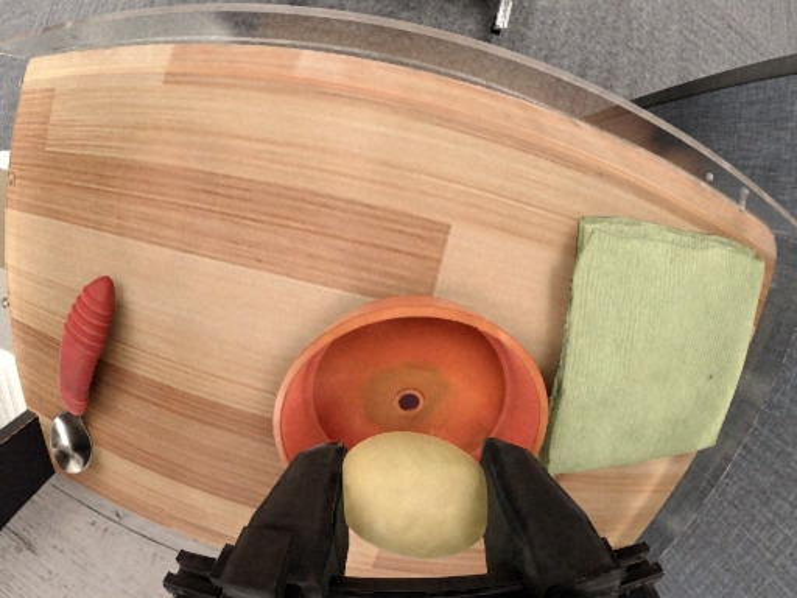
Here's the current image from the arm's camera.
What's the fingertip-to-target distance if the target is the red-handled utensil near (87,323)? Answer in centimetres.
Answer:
13.5
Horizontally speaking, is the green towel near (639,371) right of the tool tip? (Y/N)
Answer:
Y.
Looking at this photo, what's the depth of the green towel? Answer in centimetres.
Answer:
11.7
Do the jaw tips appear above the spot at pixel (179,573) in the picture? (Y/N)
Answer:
Y.
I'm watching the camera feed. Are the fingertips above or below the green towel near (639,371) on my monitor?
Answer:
Below.
